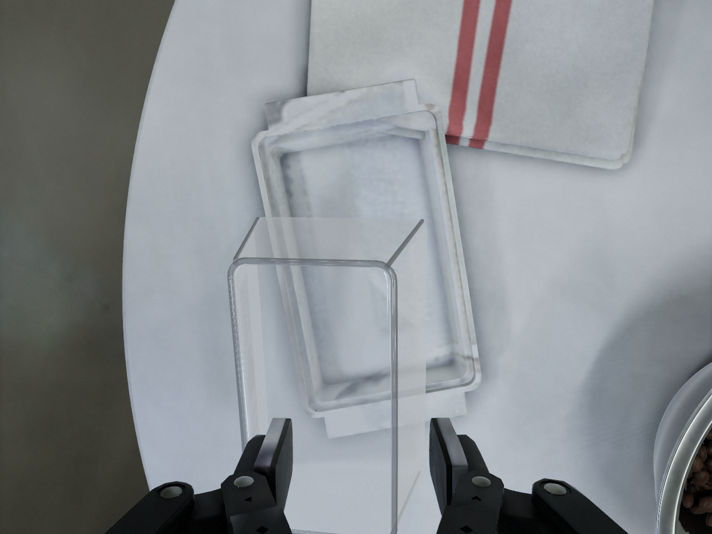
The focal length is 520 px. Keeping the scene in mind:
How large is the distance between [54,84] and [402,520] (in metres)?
1.015

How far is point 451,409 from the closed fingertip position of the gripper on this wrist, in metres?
0.107

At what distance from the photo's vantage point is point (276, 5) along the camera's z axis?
0.276 m

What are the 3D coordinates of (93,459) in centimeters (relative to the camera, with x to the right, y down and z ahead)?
(-53.6, 39.3, 106.4)

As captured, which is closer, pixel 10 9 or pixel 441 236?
pixel 441 236

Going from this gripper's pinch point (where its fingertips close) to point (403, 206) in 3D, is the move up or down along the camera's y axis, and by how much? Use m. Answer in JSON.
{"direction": "up", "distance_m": 0.096}

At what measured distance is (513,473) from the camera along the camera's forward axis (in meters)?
0.311

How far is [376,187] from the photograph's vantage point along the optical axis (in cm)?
28.6

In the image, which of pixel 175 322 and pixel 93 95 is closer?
pixel 175 322

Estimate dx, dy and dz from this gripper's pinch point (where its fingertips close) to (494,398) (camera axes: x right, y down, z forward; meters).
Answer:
(0.079, 0.015, 0.114)

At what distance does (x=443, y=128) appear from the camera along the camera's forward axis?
26.7cm

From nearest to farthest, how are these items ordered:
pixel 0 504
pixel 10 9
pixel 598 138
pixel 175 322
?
pixel 598 138
pixel 175 322
pixel 10 9
pixel 0 504

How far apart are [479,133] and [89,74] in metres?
0.946

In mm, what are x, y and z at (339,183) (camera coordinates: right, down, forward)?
(-9, -46, 285)

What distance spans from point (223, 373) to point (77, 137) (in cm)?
87.8

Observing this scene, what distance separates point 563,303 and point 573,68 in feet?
0.416

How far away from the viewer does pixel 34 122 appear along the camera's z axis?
981 millimetres

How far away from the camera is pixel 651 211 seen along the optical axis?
294 mm

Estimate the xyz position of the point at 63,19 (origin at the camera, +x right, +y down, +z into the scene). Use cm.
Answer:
(-54.0, -45.6, 96.0)

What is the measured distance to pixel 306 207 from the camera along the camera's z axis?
287 mm

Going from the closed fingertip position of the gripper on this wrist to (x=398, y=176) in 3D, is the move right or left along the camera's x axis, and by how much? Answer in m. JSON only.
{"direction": "right", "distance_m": 0.021}

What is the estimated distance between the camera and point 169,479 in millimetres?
306

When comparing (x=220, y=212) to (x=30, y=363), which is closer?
(x=220, y=212)

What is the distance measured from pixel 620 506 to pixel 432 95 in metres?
0.266

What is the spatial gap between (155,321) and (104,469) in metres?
0.952

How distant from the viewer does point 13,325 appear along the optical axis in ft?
3.367

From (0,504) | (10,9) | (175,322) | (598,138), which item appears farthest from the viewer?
(0,504)
